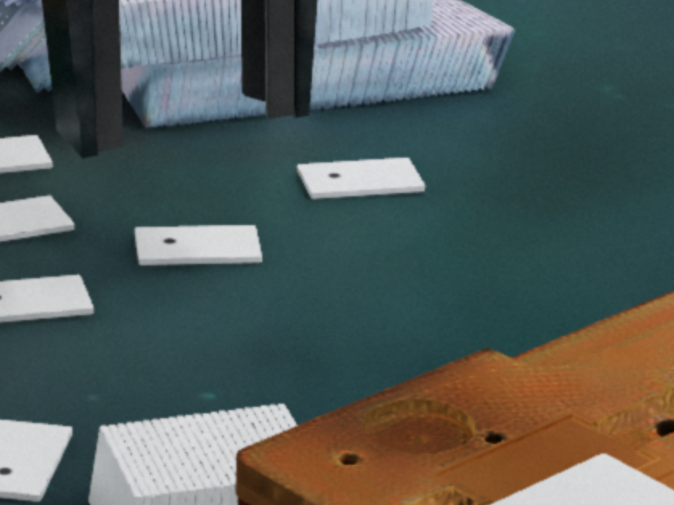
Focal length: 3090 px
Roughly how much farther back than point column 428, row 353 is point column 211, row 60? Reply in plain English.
Relative to the camera, point column 211, row 60 is deeper than point column 428, row 353 by 126 mm.
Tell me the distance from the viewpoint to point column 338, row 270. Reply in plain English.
Point column 338, row 270 appears at a camera distance of 878 mm.
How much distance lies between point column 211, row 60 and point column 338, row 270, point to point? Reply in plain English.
The 3D distance between point column 211, row 60 and point column 338, row 270 comes to 112 mm.
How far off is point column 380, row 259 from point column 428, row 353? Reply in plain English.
Between point column 428, row 353 and point column 380, row 259, the distance is 58 mm.
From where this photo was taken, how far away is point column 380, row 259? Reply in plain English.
Point column 380, row 259 appears at a camera distance of 885 mm.
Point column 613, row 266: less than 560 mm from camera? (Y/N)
N.
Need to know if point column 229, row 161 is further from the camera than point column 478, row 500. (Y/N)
Y.
